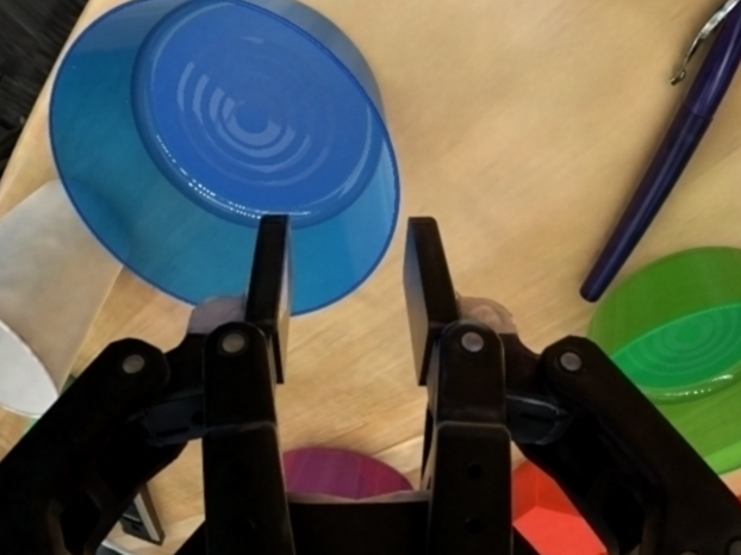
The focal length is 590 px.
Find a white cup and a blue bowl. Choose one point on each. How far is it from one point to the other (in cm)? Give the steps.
White cup: pixel (53, 298), depth ~ 21.1 cm
Blue bowl: pixel (185, 185), depth ~ 24.1 cm
Gap across the image ~ 6.5 cm
Depth gap = 24.1 - 21.1 = 3.0 cm
Straight-line distance = sqrt(gap across the image**2 + depth gap**2) = sqrt(6.5**2 + 3.0**2) = 7.2 cm
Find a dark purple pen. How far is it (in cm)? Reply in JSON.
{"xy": [637, 213], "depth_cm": 19.4}
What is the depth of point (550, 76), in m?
0.185
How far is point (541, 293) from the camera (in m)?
0.237
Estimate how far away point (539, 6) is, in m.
0.174
